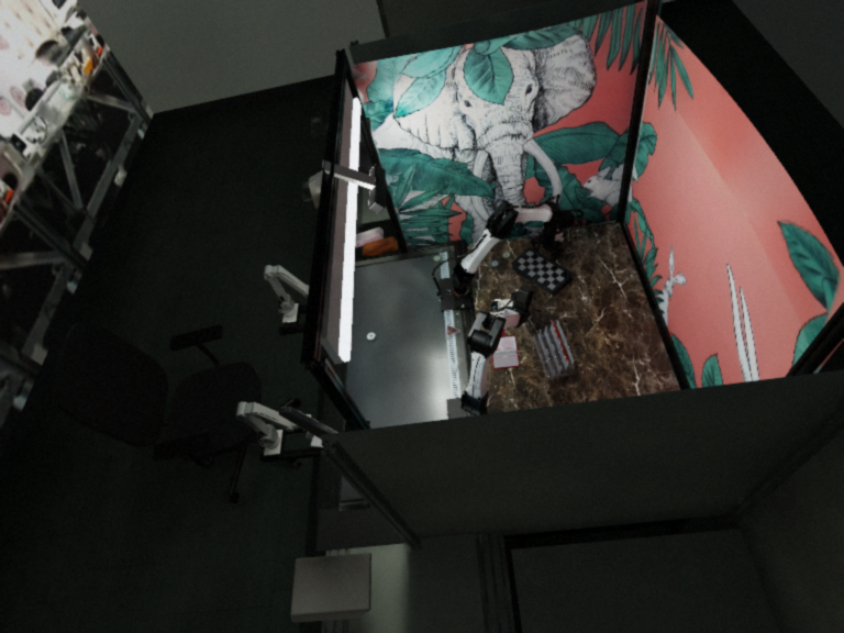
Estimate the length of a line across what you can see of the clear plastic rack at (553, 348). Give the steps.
True size ≈ 21.4 cm
Edge pixels: (545, 326), (562, 376)
Apparent size = √((562 - 545)² + (376 - 326)²) = 53 px
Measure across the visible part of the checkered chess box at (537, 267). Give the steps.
True size ≈ 24.6 cm
Edge pixels: (519, 256), (565, 286)
Apparent size = √((565 - 519)² + (286 - 256)²) = 55 px
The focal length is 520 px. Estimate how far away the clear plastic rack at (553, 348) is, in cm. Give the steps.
Distance = focal length · true size / apparent size = 520 · 21.4 / 53 = 210.0 cm
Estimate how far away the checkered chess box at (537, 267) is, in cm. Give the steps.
Distance = focal length · true size / apparent size = 520 · 24.6 / 55 = 232.6 cm
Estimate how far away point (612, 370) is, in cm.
198.4
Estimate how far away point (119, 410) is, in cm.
225.9
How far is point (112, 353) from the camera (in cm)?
233.3
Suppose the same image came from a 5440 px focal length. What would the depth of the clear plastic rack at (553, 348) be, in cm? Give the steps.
Distance = focal length · true size / apparent size = 5440 · 21.4 / 53 = 2196.5 cm
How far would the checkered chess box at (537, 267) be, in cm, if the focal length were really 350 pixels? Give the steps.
Distance = focal length · true size / apparent size = 350 · 24.6 / 55 = 156.5 cm
